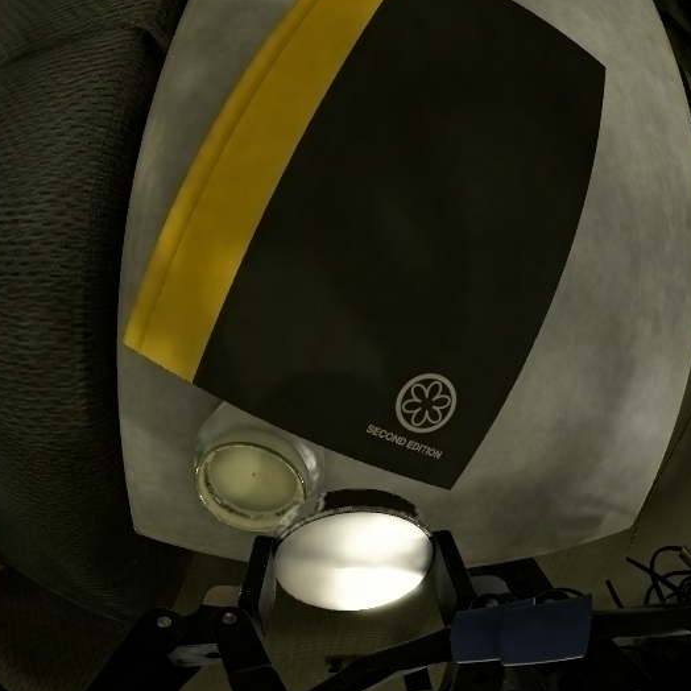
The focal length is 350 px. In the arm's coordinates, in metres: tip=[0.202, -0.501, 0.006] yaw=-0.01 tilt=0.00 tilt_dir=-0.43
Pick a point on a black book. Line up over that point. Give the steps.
Black book: at (401, 180)
Going straight down, the gripper lands at: (340, 435)
Gap right in the picture ≈ 0.018 m
Gap up in the picture ≈ 0.142 m
Picture right, in the arm's axes = (cos(yaw), sin(yaw)) = (cos(-0.01), sin(-0.01)) = (1.000, -0.010)
Picture up, in the arm's axes = (-sin(yaw), cos(yaw)) = (0.010, 1.000)
Move = gap right × picture right + gap up × picture up = 0.018 × (1.000, -0.010) + 0.142 × (0.010, 1.000) = (0.019, 0.142) m
New position = tip + move = (0.202, -0.501) + (0.019, 0.142) = (0.221, -0.359) m
Length of the move = √(0.019² + 0.142²) = 0.143 m
Already lined up (within 0.02 m)? 0.143 ≥ 0.02, so no
